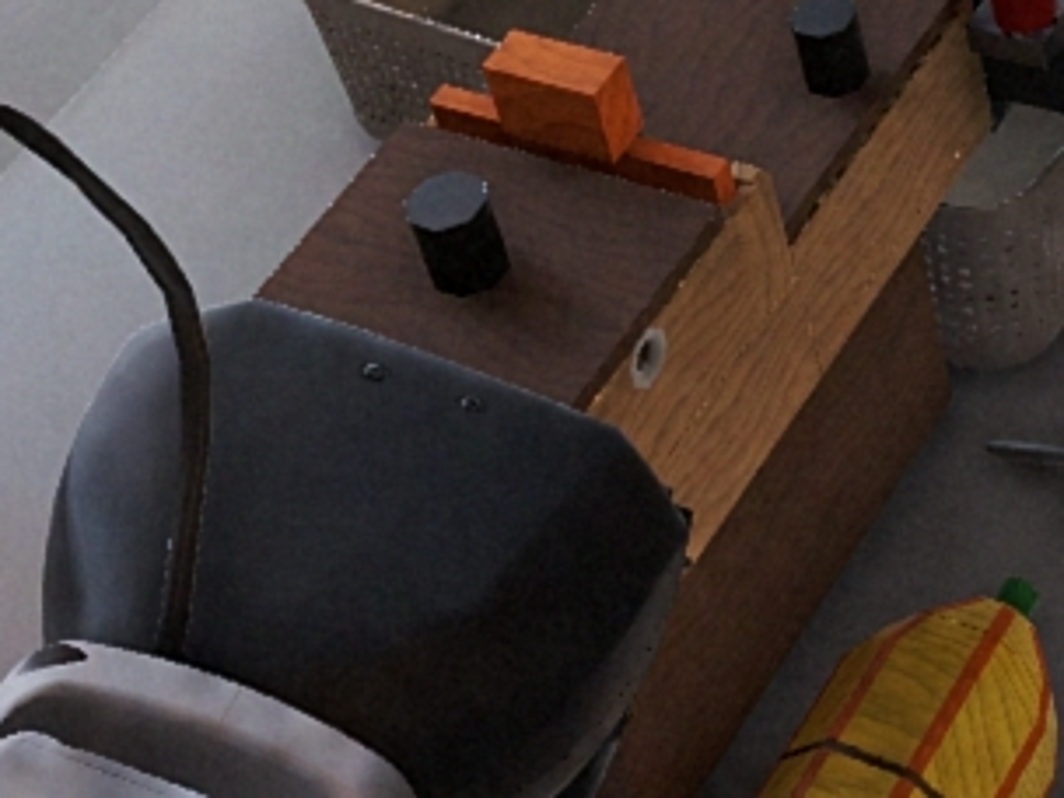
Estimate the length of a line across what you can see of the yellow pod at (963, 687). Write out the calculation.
Actual span ≈ 4.6 cm
Endpoints: (823, 687), (1049, 687)
Span in pixels = 1049 − 823 = 226 px
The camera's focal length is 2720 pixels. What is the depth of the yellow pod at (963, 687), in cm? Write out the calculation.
Depth = focal length × actual span ÷ span in pixels = 2720 × 4.6 ÷ 226 = 55.4 cm
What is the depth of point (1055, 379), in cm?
66.1
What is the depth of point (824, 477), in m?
0.613
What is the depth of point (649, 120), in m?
0.599
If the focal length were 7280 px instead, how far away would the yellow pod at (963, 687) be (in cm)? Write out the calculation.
Depth = focal length × actual span ÷ span in pixels = 7280 × 4.6 ÷ 226 = 148.2 cm
